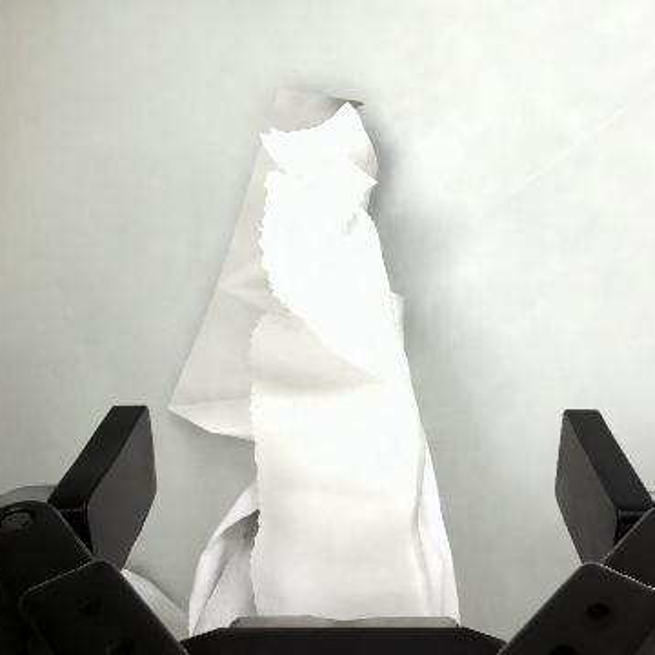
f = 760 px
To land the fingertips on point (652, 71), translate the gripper 2.8 in to the right, 2.9 in up and 1.6 in forward.
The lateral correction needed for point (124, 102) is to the left.
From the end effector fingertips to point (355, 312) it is 1.0 in.
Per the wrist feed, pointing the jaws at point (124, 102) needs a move up.
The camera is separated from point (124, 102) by 11.5 in.
